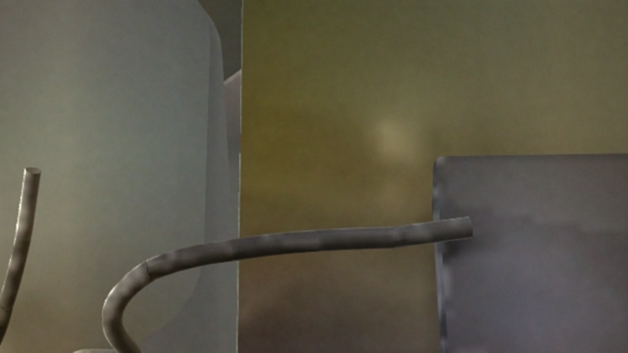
| distance camera to the thin grey cord located at (425, 230) | 40.6 in |
| distance camera to the surface at (520, 331) | 39.7 in |
| distance camera to the surface at (584, 196) | 41.9 in |
